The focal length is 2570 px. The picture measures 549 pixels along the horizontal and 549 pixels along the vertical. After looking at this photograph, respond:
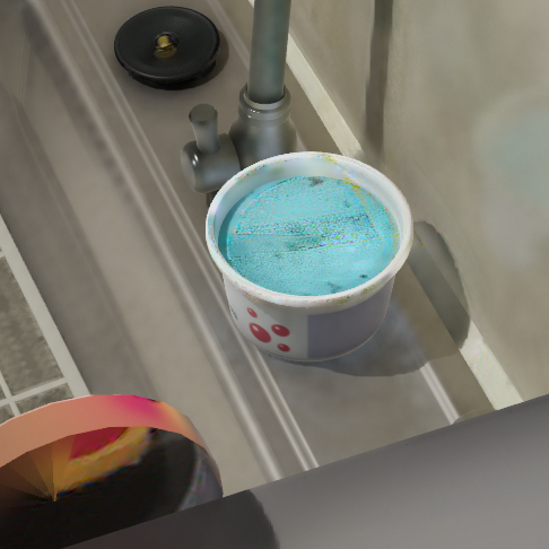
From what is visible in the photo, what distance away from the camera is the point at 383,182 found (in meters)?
1.240

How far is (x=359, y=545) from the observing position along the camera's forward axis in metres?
0.541

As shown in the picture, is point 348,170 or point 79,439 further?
point 348,170

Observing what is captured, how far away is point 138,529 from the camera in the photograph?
542mm

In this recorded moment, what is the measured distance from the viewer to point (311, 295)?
3.962 feet

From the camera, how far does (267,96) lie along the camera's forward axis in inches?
49.55

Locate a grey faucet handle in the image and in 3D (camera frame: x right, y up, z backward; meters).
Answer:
(205, 166), at (-0.034, 0.054, -1.274)

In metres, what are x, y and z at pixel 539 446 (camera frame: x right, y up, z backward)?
(0.058, -0.038, -0.561)

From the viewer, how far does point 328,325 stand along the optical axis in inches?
47.72

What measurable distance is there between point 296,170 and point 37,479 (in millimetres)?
727

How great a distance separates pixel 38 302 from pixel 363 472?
0.873 metres

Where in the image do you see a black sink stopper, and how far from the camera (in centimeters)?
(168,33), 137.9 centimeters

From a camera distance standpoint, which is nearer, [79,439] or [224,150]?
[79,439]

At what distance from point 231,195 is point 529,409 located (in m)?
0.681

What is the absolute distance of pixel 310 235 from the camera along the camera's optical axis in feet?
4.054

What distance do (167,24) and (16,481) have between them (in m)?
0.874

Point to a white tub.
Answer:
[305,253]

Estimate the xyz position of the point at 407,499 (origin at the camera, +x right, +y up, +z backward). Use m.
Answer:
(0.028, -0.048, -0.549)

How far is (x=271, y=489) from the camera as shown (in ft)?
1.806
